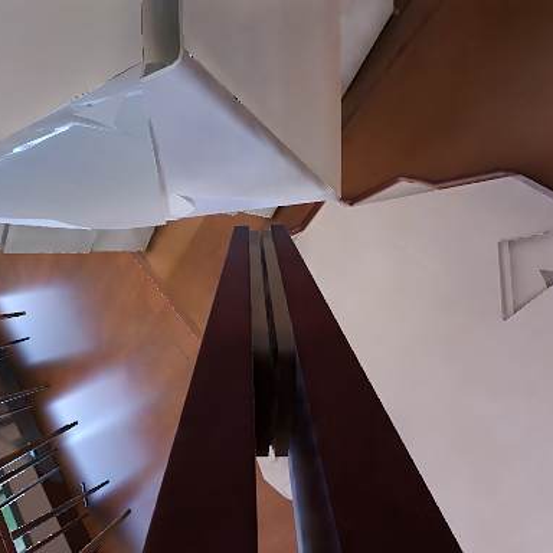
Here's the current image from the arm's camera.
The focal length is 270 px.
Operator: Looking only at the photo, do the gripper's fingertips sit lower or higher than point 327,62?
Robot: lower
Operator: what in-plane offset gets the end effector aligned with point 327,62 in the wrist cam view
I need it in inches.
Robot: 0.6 right / 1.7 up
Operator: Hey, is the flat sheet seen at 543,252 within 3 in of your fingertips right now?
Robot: no
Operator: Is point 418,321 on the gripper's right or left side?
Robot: right
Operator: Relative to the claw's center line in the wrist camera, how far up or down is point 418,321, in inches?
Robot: 3.4 down
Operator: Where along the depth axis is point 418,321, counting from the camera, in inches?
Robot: 7.3
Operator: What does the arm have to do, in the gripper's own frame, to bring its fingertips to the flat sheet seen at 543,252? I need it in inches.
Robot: 6.6 right / 1.3 down / 3.3 forward
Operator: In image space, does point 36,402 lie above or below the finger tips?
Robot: below
